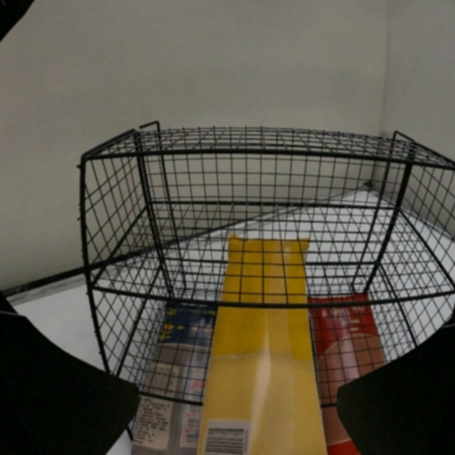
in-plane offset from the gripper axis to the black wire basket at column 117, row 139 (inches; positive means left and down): (4, -5)
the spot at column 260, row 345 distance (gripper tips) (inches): 3
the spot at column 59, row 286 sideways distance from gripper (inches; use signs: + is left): 13
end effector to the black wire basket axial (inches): 3
